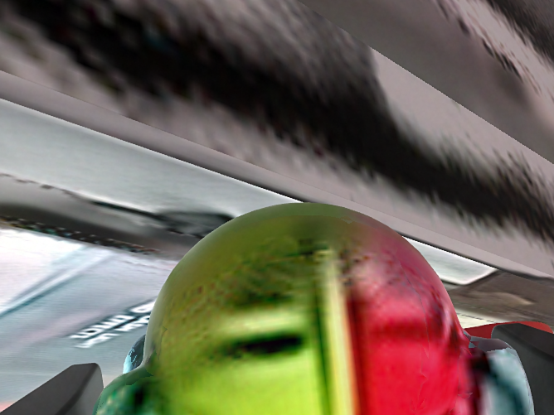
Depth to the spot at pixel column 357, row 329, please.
Estimated at 8.1 centimeters.
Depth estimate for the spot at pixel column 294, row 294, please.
8.3 centimeters, roughly.
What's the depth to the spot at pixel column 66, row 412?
I'd say 8.4 centimeters.
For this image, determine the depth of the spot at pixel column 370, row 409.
Close to 8.0 centimeters.
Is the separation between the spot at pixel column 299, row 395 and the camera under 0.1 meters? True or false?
True.
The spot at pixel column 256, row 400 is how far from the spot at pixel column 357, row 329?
1.4 centimeters
